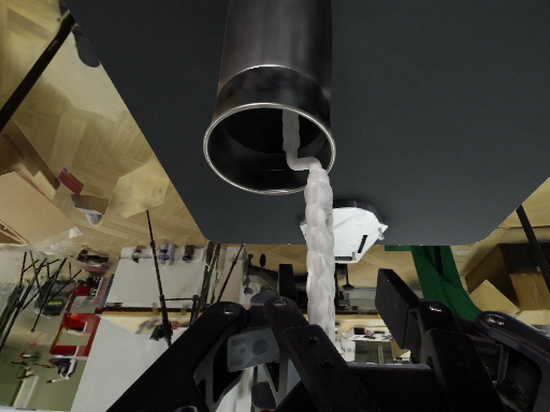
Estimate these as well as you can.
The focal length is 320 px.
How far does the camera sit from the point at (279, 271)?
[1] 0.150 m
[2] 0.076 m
1

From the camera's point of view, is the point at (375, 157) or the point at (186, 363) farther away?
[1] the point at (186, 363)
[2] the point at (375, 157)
2

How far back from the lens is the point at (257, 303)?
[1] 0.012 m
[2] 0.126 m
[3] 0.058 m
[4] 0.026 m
2

